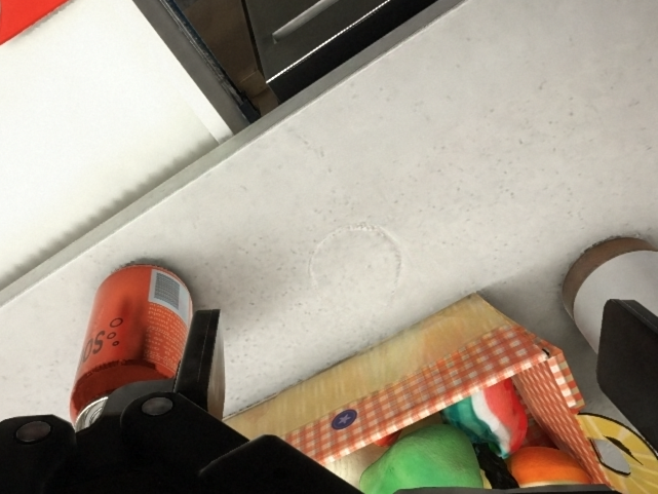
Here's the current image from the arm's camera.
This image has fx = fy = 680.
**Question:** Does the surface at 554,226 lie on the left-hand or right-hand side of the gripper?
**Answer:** right

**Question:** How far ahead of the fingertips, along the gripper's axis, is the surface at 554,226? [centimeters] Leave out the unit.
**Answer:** 28.6

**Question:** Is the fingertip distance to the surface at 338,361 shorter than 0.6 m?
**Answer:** Yes.

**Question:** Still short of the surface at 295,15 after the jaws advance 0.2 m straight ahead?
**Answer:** Yes.

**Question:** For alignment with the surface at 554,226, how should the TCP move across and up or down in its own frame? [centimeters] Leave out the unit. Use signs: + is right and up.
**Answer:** 16.4, -6.6

